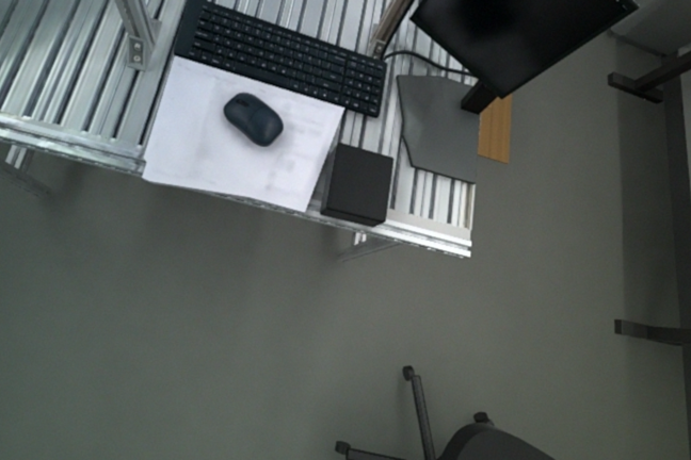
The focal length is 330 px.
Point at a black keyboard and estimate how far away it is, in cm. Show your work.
Position in the image: (295, 70)
Opposite edges: (181, 25), (383, 88)
Size in the image = sqrt((383 - 181)^2 + (88 - 25)^2) = 212 px
Physical size: about 37.3 cm
Distance from the camera = focal length * physical size / size in the image = 330 * 37.3 / 212 = 58.1 cm
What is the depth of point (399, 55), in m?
0.69
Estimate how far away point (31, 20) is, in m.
0.53
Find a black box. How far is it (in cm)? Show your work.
Position in the image: (360, 186)
Opposite edges: (351, 222), (364, 149)
Size in the image = sqrt((364 - 351)^2 + (222 - 149)^2) = 74 px
Physical size: about 12.6 cm
Distance from the camera = focal length * physical size / size in the image = 330 * 12.6 / 74 = 56.2 cm
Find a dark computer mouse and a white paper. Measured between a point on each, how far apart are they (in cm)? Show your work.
Dark computer mouse: pixel (251, 109), depth: about 53.4 cm
White paper: pixel (182, 121), depth: about 54.1 cm
Difference across the image: about 11.3 cm
Depth difference = 54.1 - 53.4 = 0.7 cm
Distance = sqrt(difference across the image^2 + depth difference^2) = sqrt(11.3^2 + 0.7^2) = 11.3 cm
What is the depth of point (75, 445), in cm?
104.6
